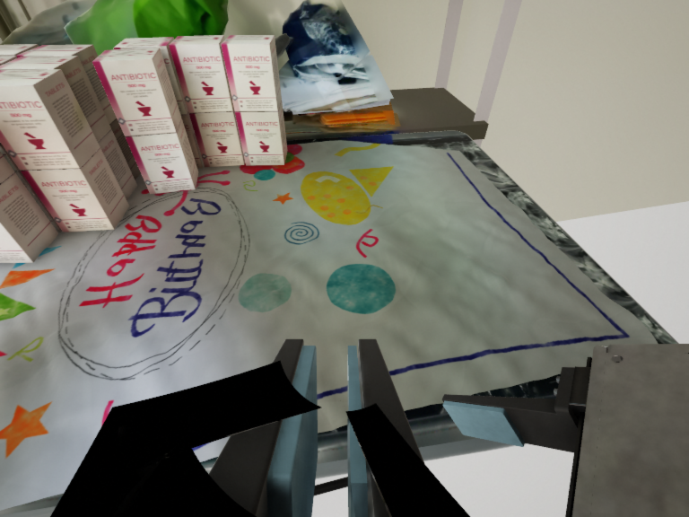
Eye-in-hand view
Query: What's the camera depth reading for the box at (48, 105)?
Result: 37.6 centimeters
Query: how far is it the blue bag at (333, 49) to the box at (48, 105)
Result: 53.9 centimeters
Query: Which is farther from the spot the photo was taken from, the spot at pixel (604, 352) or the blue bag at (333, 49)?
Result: the blue bag at (333, 49)
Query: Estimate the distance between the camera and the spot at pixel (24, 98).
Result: 36.3 centimeters
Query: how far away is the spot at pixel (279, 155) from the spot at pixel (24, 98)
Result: 32.9 centimeters
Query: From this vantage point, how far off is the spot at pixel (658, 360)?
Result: 15.6 centimeters
